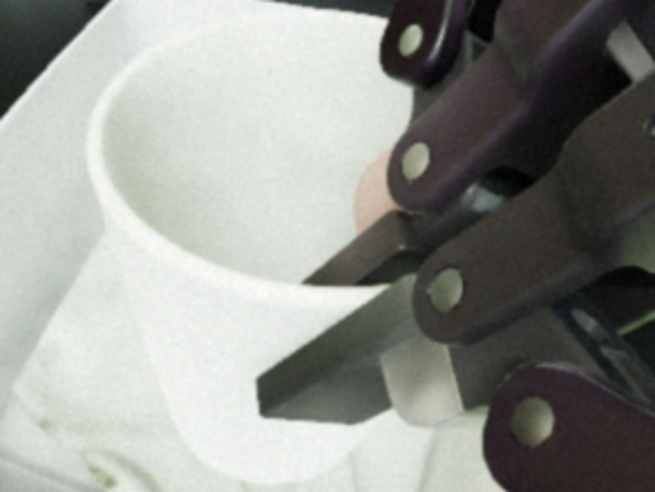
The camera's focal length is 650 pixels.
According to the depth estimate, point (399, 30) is 9 centimetres from the camera.
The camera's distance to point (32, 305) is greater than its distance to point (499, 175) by 31 centimetres.
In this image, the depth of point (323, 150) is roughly 17 centimetres.
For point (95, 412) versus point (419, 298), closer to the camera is point (419, 298).
